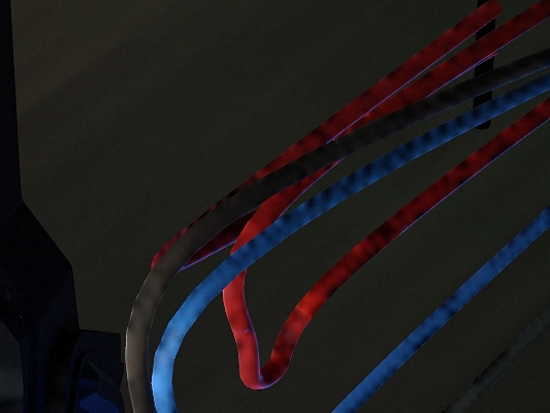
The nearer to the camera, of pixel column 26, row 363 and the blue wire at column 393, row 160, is the blue wire at column 393, row 160.
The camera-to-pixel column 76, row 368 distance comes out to 76.1 cm.
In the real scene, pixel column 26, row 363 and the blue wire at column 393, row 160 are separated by 31.7 cm, point to point.
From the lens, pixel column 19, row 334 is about 72.9 cm away.
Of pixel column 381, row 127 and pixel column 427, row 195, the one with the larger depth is pixel column 427, row 195.
